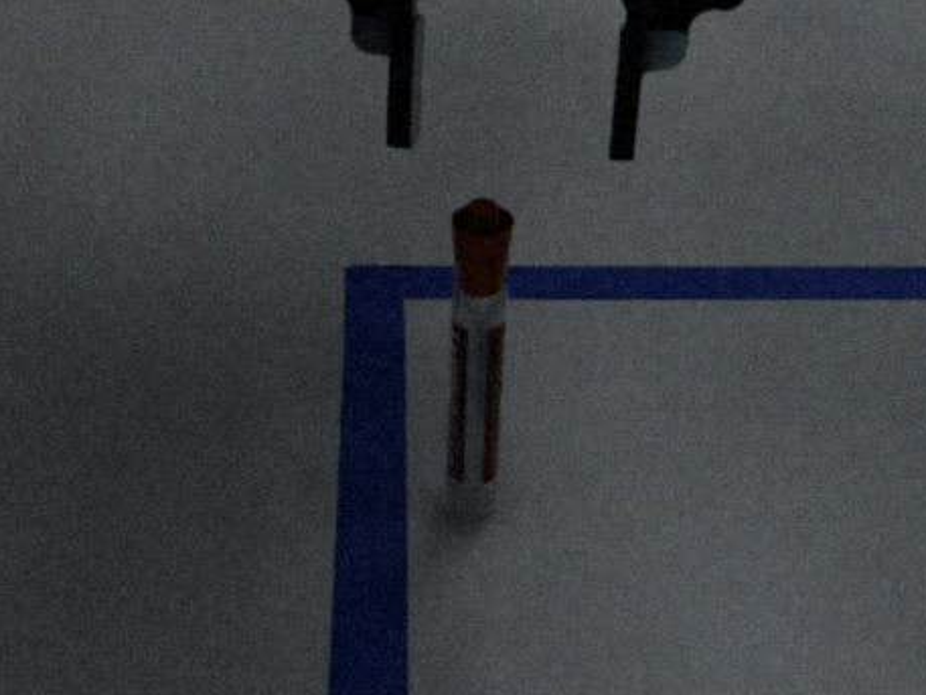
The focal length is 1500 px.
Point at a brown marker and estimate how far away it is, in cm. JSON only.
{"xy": [463, 501], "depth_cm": 50.0}
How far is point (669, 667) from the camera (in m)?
0.456
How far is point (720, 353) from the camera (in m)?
0.579
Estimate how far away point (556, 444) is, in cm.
53.7
